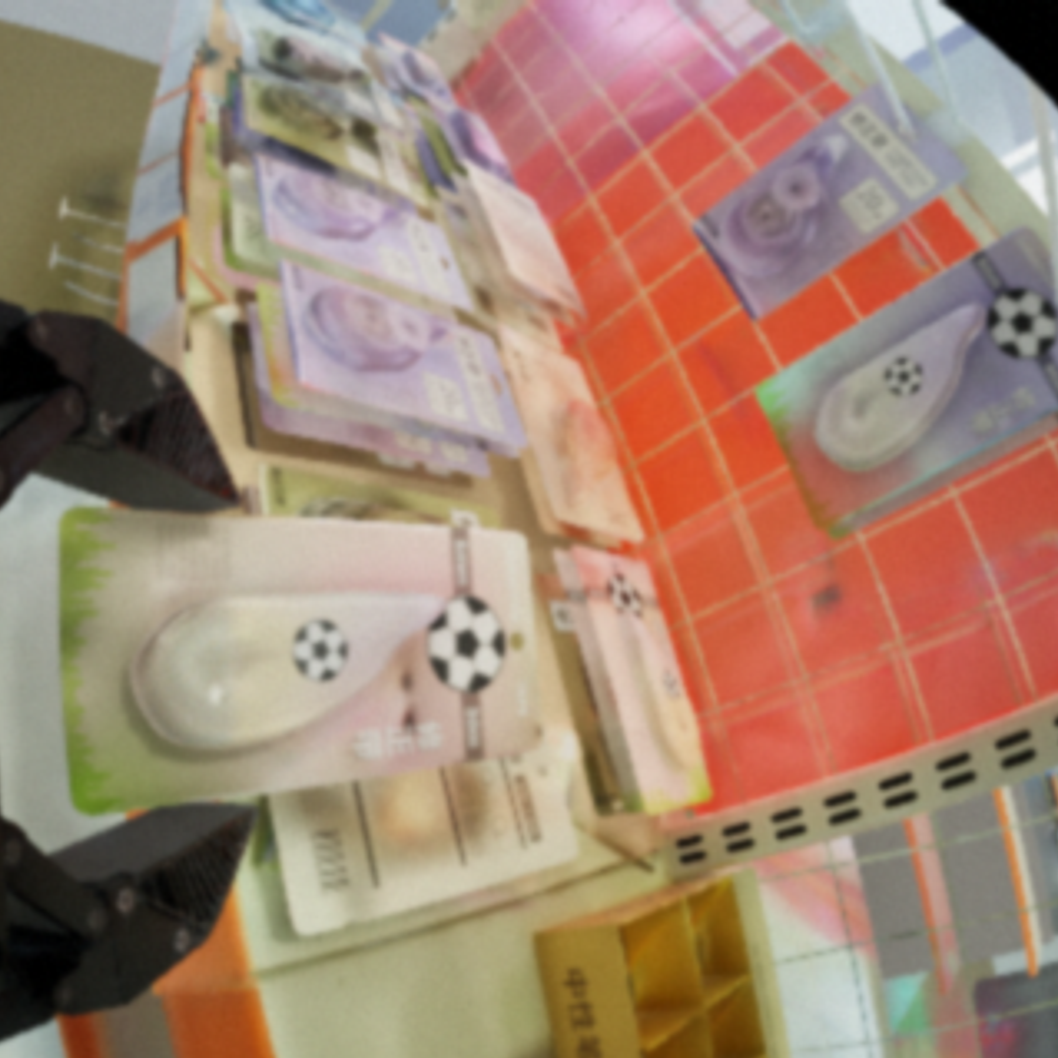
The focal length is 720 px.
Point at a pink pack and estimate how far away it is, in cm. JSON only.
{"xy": [303, 651], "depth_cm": 19.2}
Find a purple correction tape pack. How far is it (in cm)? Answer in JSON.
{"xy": [456, 363], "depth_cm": 37.8}
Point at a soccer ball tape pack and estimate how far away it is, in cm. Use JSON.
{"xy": [883, 429], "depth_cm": 25.6}
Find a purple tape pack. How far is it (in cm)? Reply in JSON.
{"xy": [827, 207], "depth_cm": 29.8}
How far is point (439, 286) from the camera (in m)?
0.407
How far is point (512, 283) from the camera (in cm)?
47.2
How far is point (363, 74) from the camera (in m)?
0.456
